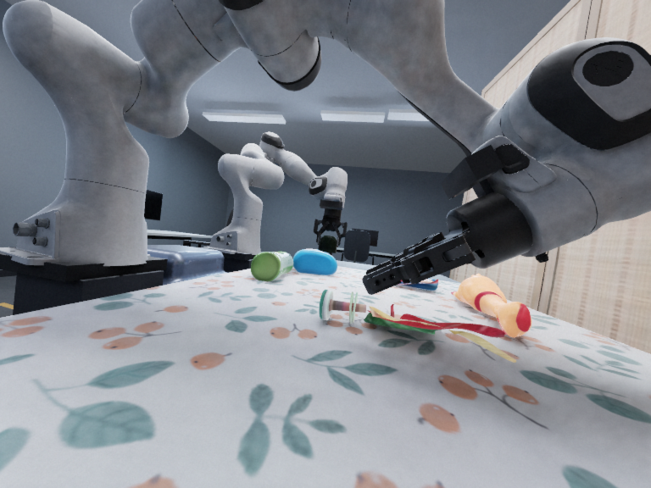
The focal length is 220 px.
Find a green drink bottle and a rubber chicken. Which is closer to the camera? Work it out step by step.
Green drink bottle: at (278, 265), depth: about 47.7 cm
Rubber chicken: at (490, 294), depth: about 41.9 cm
Compare the depths: 41.9 < 47.7
Closer to the camera: rubber chicken
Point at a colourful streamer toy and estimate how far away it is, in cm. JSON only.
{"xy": [379, 318], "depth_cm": 28.7}
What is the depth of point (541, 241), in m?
0.211
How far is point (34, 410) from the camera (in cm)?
11.3
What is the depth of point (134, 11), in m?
0.337
